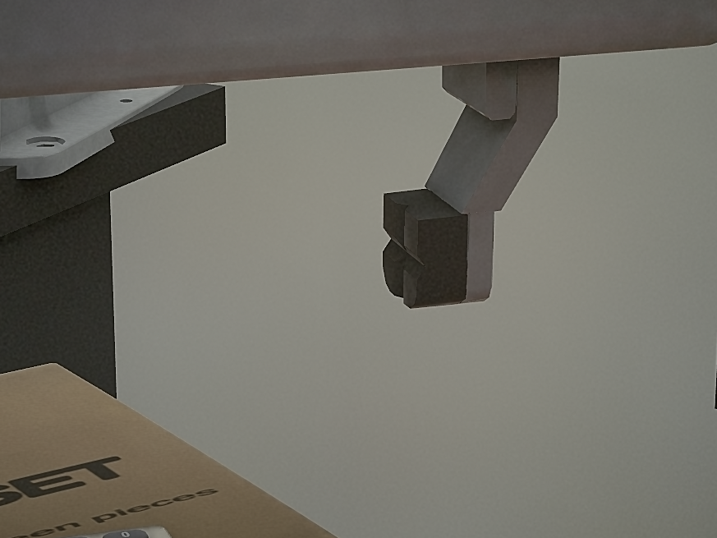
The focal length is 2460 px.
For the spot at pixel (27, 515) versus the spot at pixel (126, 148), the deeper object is the spot at pixel (126, 148).
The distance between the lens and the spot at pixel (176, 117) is 112 centimetres.
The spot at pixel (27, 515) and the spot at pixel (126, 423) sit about 6 centimetres from each other.
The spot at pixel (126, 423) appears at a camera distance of 58 centimetres.
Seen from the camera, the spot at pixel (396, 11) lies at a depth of 41 centimetres.
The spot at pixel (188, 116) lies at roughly 113 centimetres from the camera.
